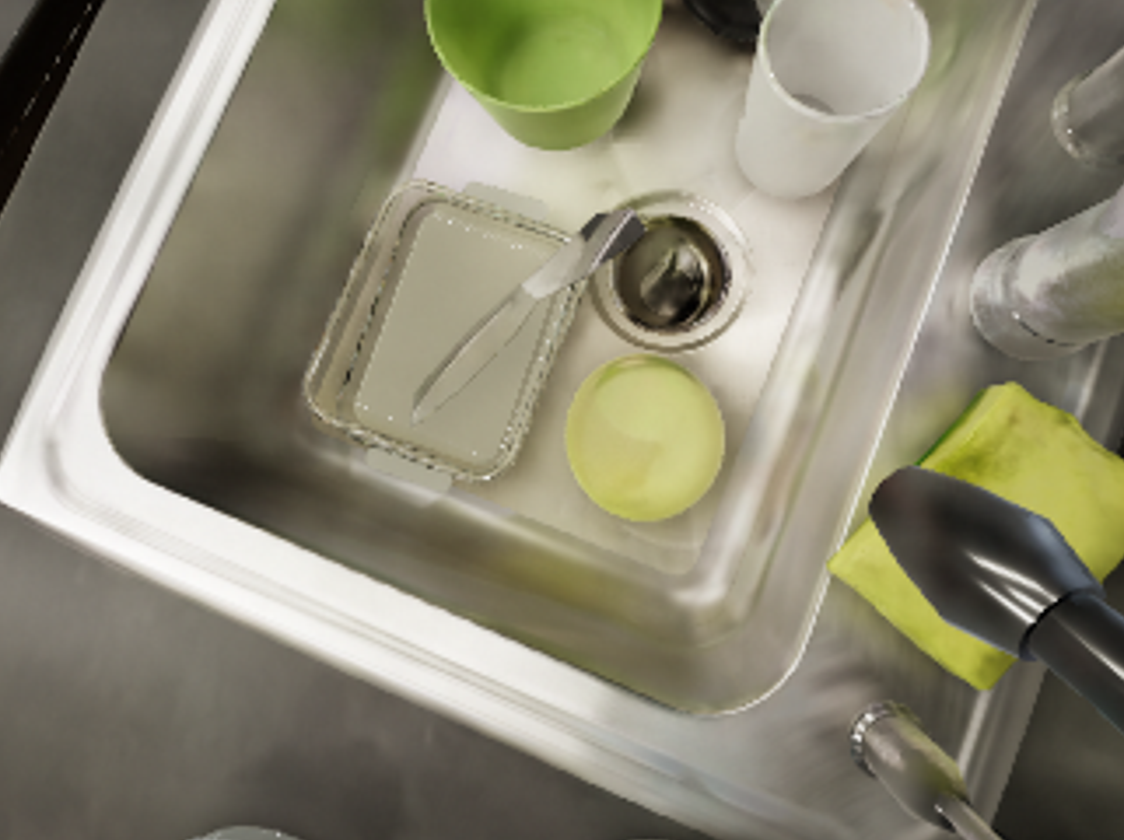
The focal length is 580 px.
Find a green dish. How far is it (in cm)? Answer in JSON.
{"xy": [537, 47], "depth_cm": 42.8}
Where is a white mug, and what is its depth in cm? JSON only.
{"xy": [856, 78], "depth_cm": 37.5}
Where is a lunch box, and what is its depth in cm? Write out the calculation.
Pixel: (442, 274)
Endpoints: (395, 451), (500, 206)
Size in the image = sqrt((500 - 395)**2 + (451 - 206)**2) = 267 px
Real size ~ 17.7 cm
Depth = focal length * real size / size in the image = 580 * 17.7 / 267 = 38.4 cm
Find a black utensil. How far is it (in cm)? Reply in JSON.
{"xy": [716, 5], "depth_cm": 41.8}
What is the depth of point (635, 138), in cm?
42.7
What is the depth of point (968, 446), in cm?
23.7
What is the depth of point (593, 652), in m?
0.291
